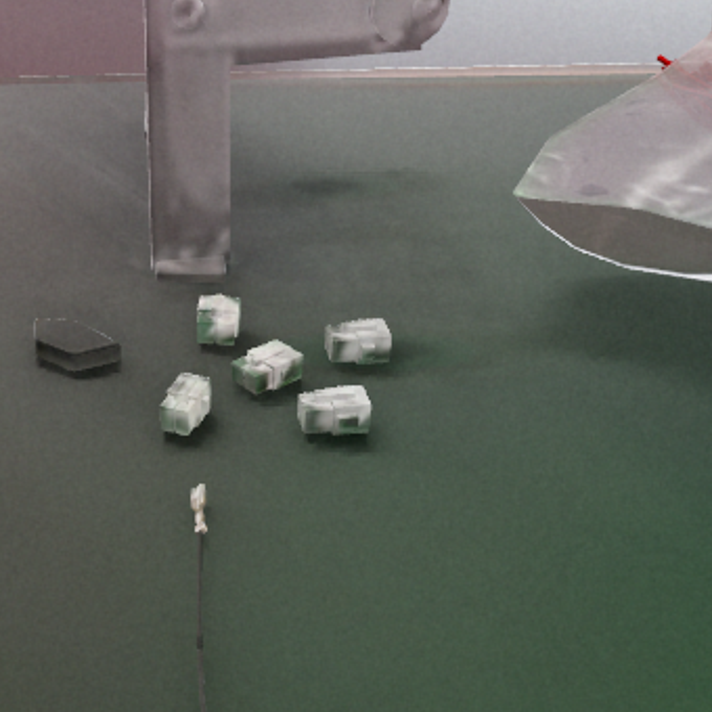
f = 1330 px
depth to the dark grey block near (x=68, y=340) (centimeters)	40.2
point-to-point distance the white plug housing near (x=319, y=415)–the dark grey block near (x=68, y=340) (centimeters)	8.5
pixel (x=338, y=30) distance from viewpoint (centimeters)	43.5
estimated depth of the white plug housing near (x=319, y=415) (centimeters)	37.6
